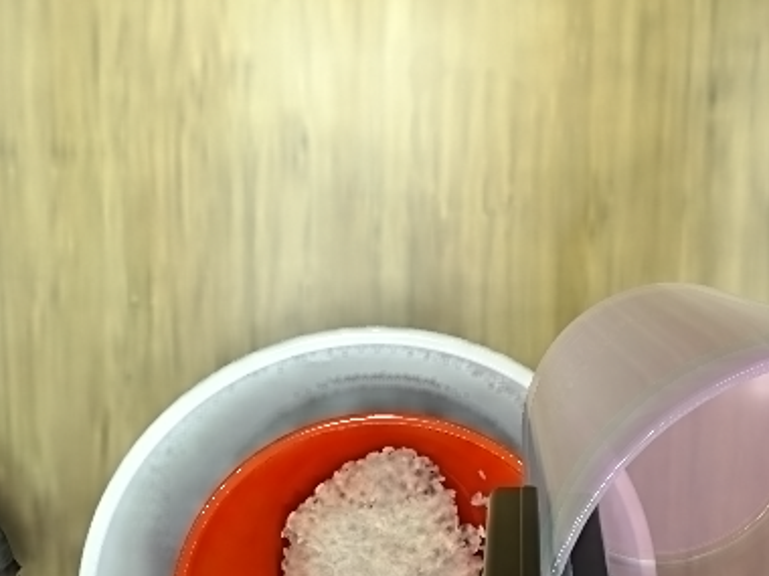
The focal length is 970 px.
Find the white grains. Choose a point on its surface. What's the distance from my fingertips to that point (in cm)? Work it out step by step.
Where the fingertips would meet: pixel (537, 561), depth ≈ 13.6 cm
White grains: pixel (393, 480), depth ≈ 29.7 cm
Forward = object depth - fingertip depth = 29.7 - 13.6 = 16.1 cm
Right of the fingertips ≈ -3.9 cm
Down from the fingertips ≈ 3.2 cm
Straight-line distance = √(forward² + right² + down²) = √(16.1² + (-3.9)² + 3.2²) = 16.9 cm
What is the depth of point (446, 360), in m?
0.266
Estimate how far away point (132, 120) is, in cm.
29.2
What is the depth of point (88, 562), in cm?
25.7
